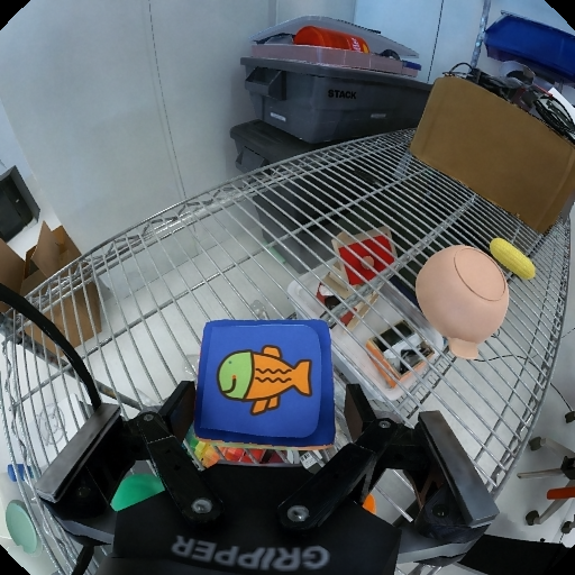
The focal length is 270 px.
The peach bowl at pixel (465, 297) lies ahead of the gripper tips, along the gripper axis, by 69 mm.
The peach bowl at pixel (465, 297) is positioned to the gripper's right.
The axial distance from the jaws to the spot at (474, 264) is 93 mm.
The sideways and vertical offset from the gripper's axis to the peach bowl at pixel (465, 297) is 182 mm to the right and 43 mm up.
